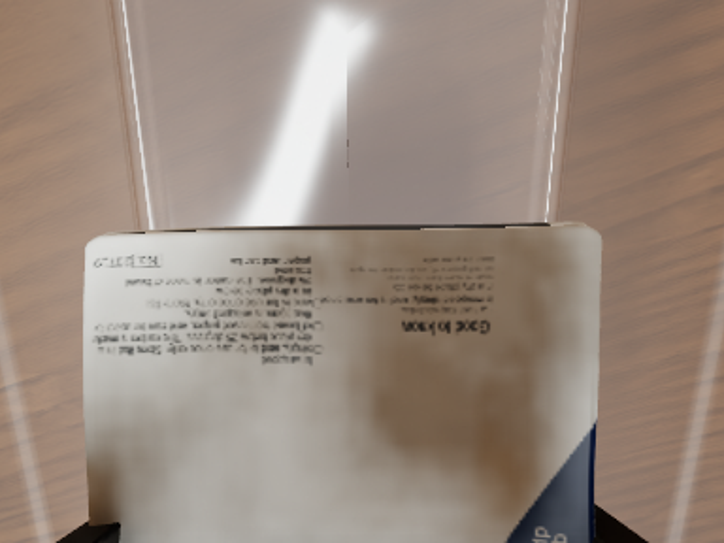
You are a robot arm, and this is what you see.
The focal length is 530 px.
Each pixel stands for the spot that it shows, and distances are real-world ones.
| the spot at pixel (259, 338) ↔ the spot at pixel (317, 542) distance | 3 centimeters |
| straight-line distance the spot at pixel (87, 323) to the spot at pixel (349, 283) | 4 centimeters |
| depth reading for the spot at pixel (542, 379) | 8 centimeters |
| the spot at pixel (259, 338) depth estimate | 8 centimeters |
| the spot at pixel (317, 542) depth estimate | 8 centimeters |
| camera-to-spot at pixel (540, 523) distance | 8 centimeters |
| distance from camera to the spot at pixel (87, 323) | 8 centimeters |
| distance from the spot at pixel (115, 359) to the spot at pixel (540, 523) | 7 centimeters |
